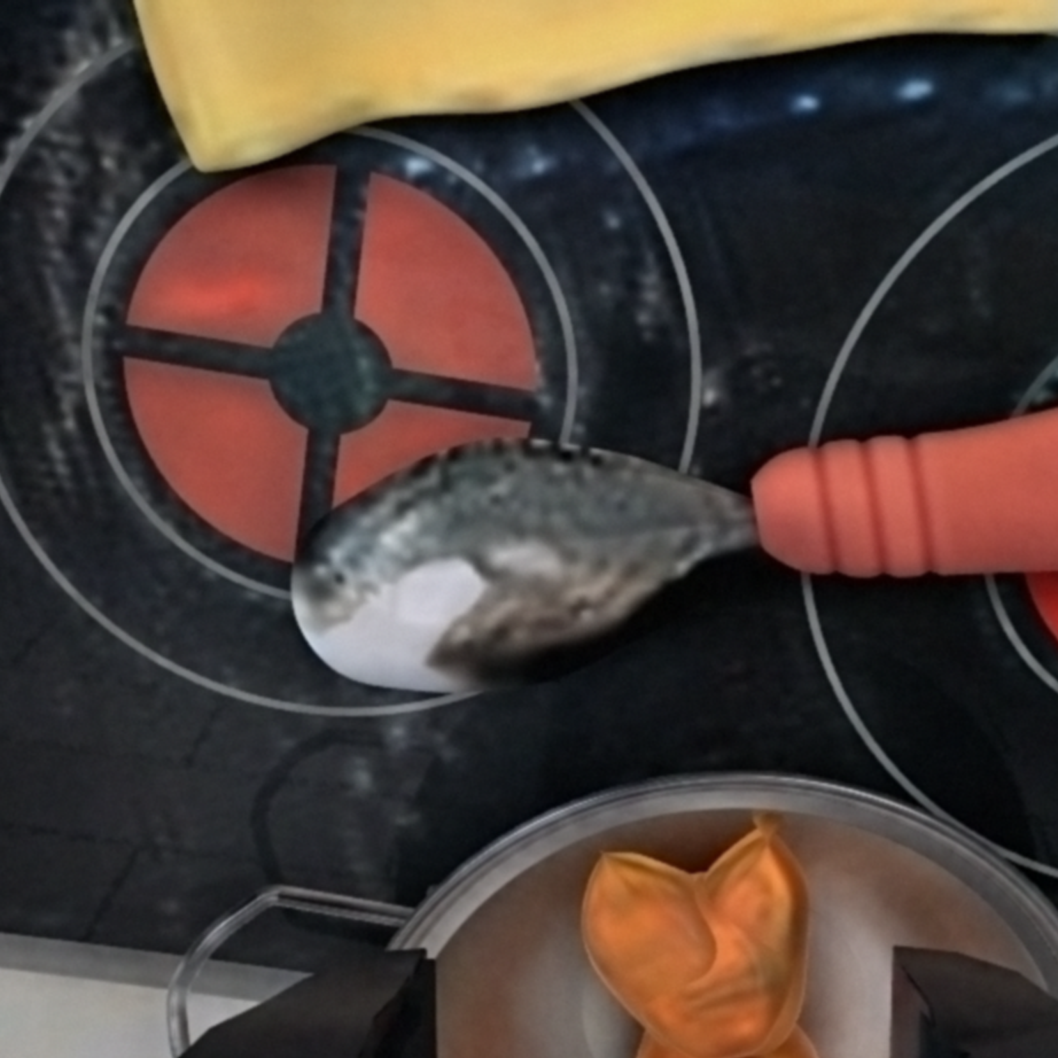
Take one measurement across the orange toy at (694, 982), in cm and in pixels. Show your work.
Physical span ≈ 2.5 cm
Endpoints: (611, 992), (806, 971)
Apparent span = √((806 − 611)² + (992 − 971)²) = 196 px
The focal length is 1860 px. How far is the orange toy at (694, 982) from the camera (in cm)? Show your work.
Depth = focal length × physical span ÷ apparent span = 1860 × 2.5 ÷ 196 = 23.7 cm
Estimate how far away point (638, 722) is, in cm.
24.7
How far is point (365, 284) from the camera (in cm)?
22.7
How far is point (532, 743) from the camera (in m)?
0.25
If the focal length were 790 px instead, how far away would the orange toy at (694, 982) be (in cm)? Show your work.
Depth = focal length × physical span ÷ apparent span = 790 × 2.5 ÷ 196 = 10.1 cm
